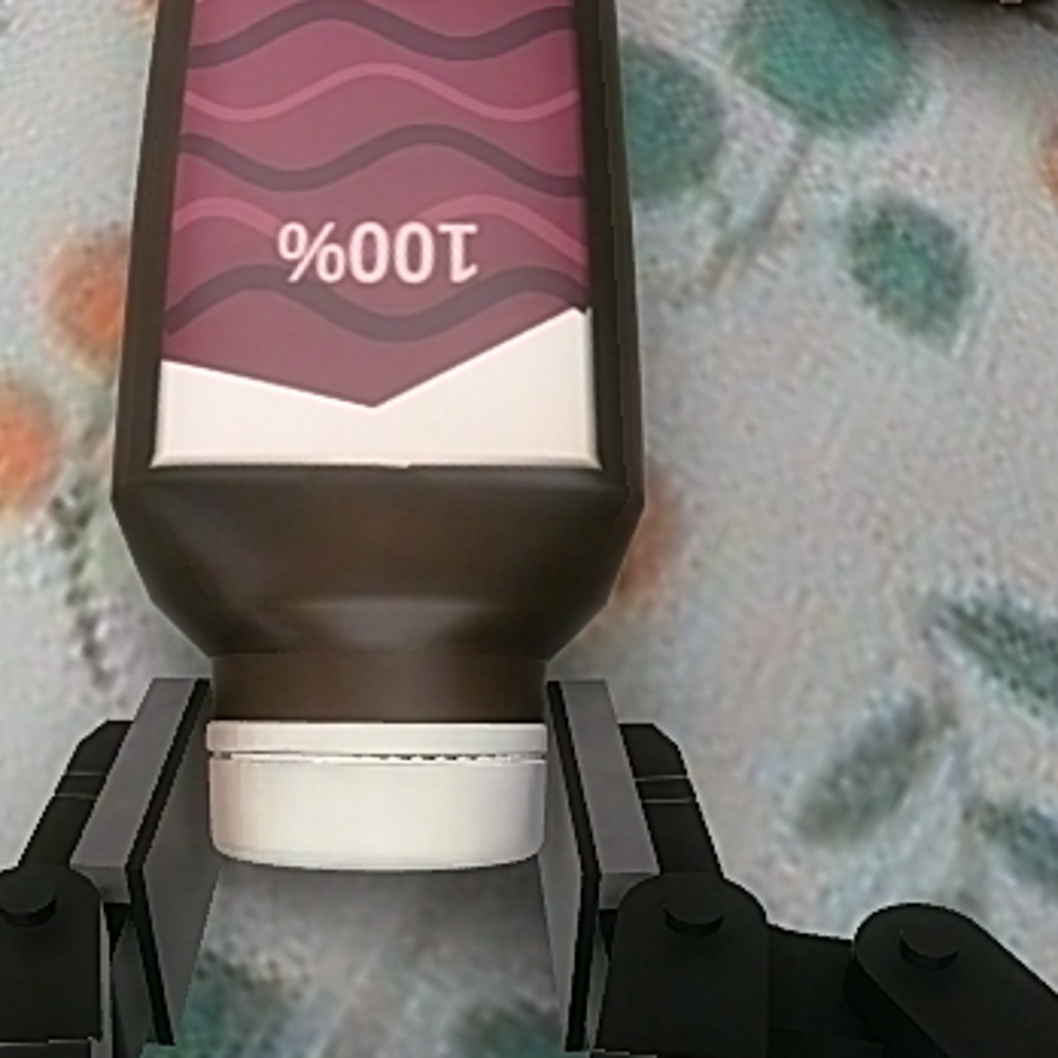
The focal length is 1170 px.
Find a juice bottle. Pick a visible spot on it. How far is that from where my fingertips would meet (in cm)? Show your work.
Where the fingertips would meet: at (377, 778), depth ≈ 12.6 cm
Juice bottle: at (329, 445), depth ≈ 11.1 cm
Forward = object depth − fingertip depth = 11.1 − 12.6 = -1.5 cm
Right of the fingertips ≈ -0.4 cm
Down from the fingertips ≈ -3.6 cm
Straight-line distance = √(forward² + right² + down²) = √((-1.5)² + (-0.4)² + (-3.6)²) = 3.9 cm
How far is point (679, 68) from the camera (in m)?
0.170
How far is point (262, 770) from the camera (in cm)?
11.1
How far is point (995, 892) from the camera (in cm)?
14.4
